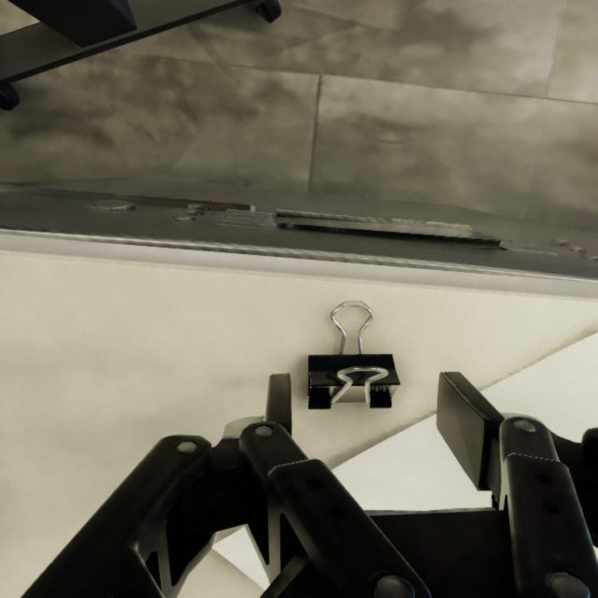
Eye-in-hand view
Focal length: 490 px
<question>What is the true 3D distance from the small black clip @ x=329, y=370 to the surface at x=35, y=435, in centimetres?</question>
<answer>11.9 cm</answer>
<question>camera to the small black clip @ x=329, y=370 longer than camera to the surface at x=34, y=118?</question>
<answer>no</answer>
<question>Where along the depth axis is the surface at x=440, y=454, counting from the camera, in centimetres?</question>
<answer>20.0 cm</answer>
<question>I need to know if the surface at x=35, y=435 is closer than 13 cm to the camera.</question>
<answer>no</answer>
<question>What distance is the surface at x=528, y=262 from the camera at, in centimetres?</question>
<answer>24.3 cm</answer>
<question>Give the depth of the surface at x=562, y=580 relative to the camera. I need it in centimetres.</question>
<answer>7.1 cm</answer>
